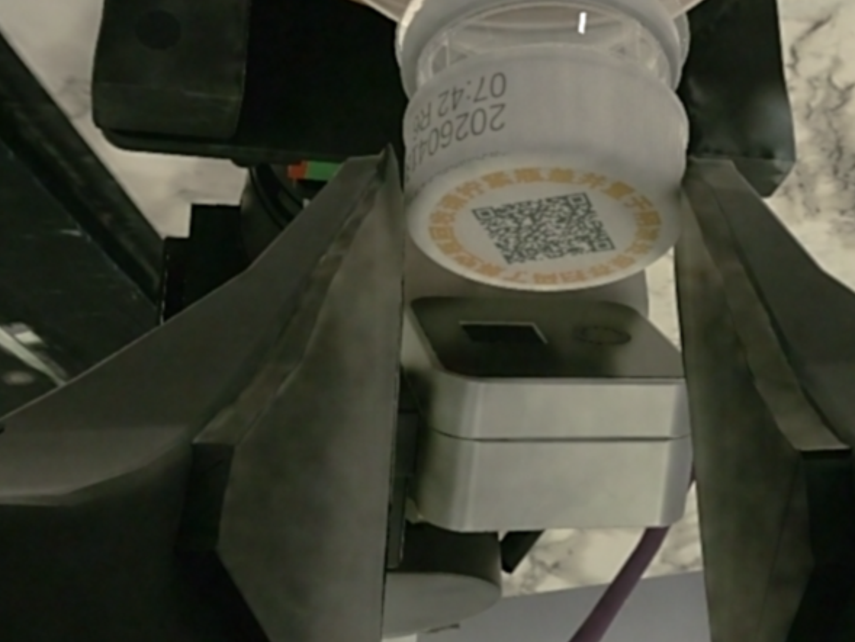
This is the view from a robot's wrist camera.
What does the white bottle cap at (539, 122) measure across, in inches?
1.1in.
